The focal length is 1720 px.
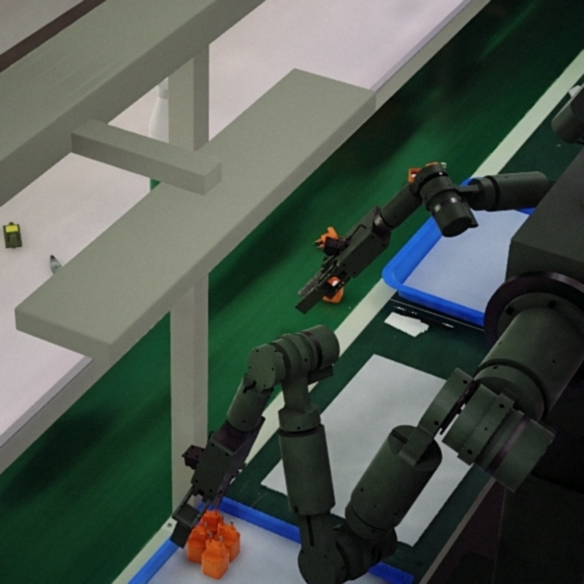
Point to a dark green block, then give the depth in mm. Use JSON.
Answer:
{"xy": [11, 233], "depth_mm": 2473}

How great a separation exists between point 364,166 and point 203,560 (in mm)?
1237

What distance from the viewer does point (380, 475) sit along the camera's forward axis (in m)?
2.221

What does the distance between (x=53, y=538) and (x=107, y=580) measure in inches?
4.93

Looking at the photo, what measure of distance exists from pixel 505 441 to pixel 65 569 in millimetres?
813

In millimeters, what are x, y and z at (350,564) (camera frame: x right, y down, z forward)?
(79, 366, 2316)

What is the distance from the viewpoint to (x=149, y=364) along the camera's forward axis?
3.008 meters

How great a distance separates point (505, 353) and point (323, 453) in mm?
276

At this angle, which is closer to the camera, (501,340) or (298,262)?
(501,340)

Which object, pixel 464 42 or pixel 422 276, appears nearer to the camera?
pixel 422 276

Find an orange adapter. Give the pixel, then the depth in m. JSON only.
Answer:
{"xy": [216, 556], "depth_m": 2.554}

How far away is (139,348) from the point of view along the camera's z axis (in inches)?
119.90

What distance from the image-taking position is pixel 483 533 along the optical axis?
12.301 ft

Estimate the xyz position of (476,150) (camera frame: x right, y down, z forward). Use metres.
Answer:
(0.390, -0.299, 3.636)

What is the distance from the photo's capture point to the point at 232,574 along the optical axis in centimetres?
258.0

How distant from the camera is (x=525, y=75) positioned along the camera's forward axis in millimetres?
3912

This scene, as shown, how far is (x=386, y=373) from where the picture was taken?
2997mm

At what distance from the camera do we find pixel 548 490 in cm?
260.6

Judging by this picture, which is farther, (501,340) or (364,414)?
(364,414)

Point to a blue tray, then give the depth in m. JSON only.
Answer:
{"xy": [231, 508], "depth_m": 2.678}
